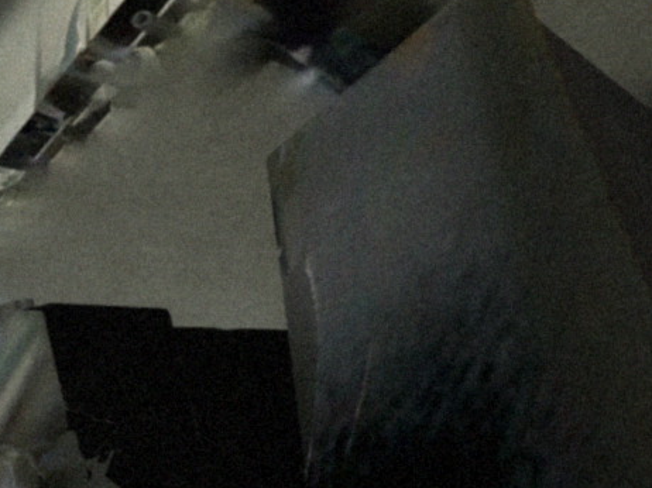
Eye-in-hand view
What distance is pixel column 326, row 138 from the camera at? Answer in centimeters. Roughly is fine. Spell it out.

thirty-five centimetres

Looking at this photo, what's the depth of pixel column 418, row 127? Answer in centimeters. Roughly is fine. Spell it out.

thirty-one centimetres

Give the depth of pixel column 548, row 480 relative to the camera. Answer in centimeters. Roughly is fine. Spell it out.

twenty-three centimetres

Estimate how far from the lens pixel column 388, row 343 is. Answer in centimeters. Roughly is fine. Spell it out.

twenty-nine centimetres

What is the distance between the camera and pixel column 292, row 188? Answer in centimeters. Roughly is fine. Spell it out.

thirty-six centimetres

